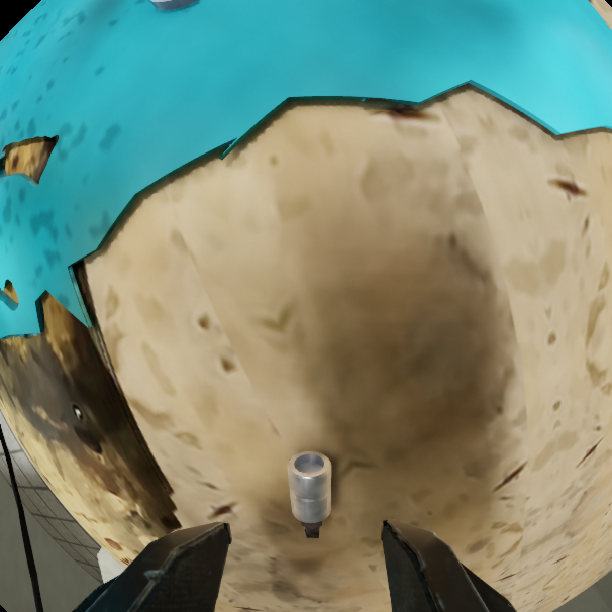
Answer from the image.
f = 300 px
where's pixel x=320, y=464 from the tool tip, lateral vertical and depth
Right 5 millimeters; up 17 millimeters; forward 9 millimeters.
